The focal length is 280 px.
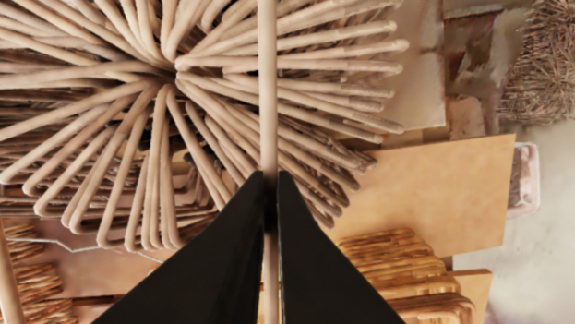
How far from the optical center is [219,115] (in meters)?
0.137

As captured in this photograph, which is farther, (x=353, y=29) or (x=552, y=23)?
(x=552, y=23)

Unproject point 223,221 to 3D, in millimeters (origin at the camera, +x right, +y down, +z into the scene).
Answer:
(-13, 12, 56)

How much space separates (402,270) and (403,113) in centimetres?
17.2

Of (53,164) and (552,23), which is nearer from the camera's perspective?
(53,164)

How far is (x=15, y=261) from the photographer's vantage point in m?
0.309

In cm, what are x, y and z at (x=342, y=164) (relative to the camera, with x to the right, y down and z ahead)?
(2.9, 0.1, 14.8)

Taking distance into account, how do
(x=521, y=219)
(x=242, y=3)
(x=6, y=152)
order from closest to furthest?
(x=242, y=3), (x=6, y=152), (x=521, y=219)

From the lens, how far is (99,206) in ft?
1.044

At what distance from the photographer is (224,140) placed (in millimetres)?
138

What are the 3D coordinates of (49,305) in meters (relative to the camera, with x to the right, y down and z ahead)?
(-0.328, 0.197, 0.380)

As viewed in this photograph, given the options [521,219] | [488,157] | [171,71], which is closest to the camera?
[171,71]

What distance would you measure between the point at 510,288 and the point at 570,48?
1187 mm

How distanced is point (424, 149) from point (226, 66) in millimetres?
275

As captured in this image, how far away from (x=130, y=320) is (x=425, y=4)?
367mm

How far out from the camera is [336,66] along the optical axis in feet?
0.441

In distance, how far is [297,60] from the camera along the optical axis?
0.132 metres

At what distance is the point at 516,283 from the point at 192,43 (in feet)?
6.464

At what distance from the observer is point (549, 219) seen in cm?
141.3

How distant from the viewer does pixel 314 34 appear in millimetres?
134

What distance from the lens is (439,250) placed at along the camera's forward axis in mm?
355

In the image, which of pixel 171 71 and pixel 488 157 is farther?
pixel 488 157

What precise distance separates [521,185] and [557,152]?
24.8cm
